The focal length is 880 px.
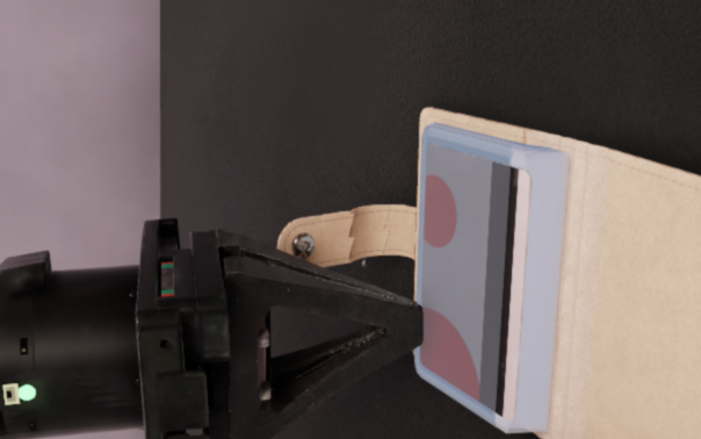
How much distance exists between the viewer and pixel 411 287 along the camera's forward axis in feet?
1.197

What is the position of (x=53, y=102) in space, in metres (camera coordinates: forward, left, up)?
(0.630, 0.212, 0.084)

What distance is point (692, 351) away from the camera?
0.231 m

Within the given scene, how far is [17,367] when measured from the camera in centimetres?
27.9

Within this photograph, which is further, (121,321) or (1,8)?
(1,8)

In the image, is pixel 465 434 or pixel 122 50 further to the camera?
pixel 122 50

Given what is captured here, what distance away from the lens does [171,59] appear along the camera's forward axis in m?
0.567

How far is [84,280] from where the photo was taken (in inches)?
11.69

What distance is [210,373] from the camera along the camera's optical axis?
32.4 cm

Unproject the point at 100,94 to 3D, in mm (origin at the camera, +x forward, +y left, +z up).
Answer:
(646, 183, 91)

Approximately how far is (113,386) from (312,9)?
200 mm

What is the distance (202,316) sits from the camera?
266 millimetres

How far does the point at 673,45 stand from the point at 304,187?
0.224m

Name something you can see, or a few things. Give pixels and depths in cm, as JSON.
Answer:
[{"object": "red circle card", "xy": [520, 178], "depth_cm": 27.5}, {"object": "beige card holder", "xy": [619, 281], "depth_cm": 25.7}]

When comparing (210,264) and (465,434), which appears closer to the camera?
(210,264)

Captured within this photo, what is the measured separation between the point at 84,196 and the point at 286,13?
0.308m

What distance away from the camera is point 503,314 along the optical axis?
0.291 meters

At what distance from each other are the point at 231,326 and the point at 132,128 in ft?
1.350
